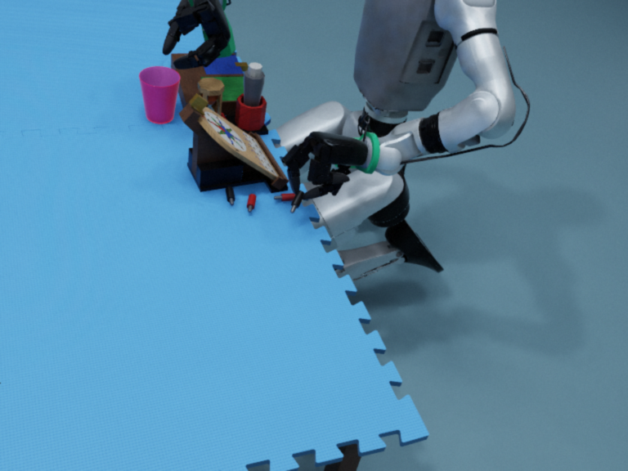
Question: Is the distance from the camera to point [465, 316] greater than the distance to the board at [221, 126]? (Y/N)
Answer: Y.

Question: farther from camera: point [388, 279] or point [456, 390]?
Answer: Point [388, 279].

Question: Which of the easel at [213, 164] and point [486, 270] is at the greater distance from the camera?
Answer: Point [486, 270].

Question: At what distance from the camera does the pink cup at [163, 83] appear? Report lengths in feet. Round it. Don't use digits.
Answer: Four feet.

